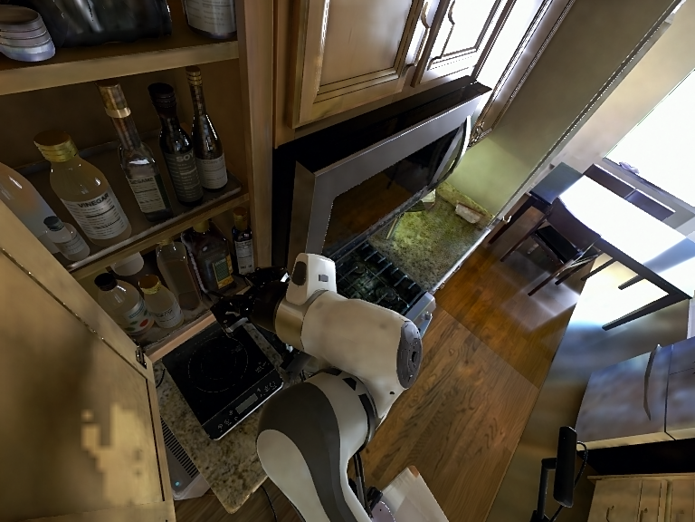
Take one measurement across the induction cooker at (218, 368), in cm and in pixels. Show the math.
True span: about 35.3 cm
Edges: (197, 335), (249, 414)
Span in pixels = sqrt((249 - 197)^2 + (414 - 335)^2) = 95 px
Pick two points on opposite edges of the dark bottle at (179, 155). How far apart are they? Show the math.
True span: about 19.2 cm
Edges: (156, 83), (195, 205)
Span in pixels = sqrt((195 - 156)^2 + (205 - 83)^2) = 128 px
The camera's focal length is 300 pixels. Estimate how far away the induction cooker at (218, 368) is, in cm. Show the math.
Depth = focal length * true span / span in pixels = 300 * 35.3 / 95 = 111.5 cm
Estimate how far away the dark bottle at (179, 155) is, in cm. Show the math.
Depth = focal length * true span / span in pixels = 300 * 19.2 / 128 = 45.0 cm
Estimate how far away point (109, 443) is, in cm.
37.8
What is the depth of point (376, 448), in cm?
191.3
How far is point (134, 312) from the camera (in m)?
0.62
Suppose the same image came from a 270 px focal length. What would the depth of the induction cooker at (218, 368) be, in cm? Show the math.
Depth = focal length * true span / span in pixels = 270 * 35.3 / 95 = 100.3 cm
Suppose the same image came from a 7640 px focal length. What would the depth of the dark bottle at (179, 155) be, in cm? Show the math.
Depth = focal length * true span / span in pixels = 7640 * 19.2 / 128 = 1146.0 cm
